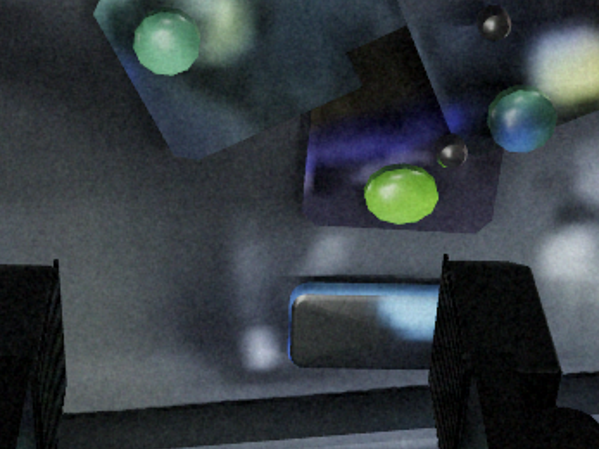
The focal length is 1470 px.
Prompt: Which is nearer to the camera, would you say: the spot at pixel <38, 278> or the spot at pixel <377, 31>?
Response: That would be the spot at pixel <38, 278>.

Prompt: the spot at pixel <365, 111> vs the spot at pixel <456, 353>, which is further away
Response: The spot at pixel <365, 111>, by depth.

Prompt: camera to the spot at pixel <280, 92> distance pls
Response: The depth is 186 mm.

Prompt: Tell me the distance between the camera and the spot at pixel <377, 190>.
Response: 191 mm.

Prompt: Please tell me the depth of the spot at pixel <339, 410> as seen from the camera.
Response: 208 mm.

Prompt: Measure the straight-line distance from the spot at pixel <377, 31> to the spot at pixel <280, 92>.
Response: Just about 14 mm.

